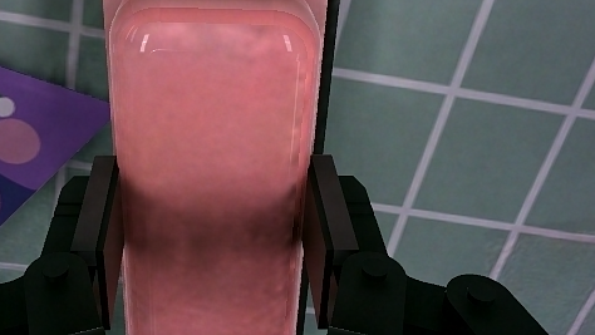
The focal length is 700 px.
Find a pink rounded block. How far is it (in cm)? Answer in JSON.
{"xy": [230, 55], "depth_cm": 14.4}
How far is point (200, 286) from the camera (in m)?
0.175
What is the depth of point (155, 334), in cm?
18.3
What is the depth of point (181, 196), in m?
0.161
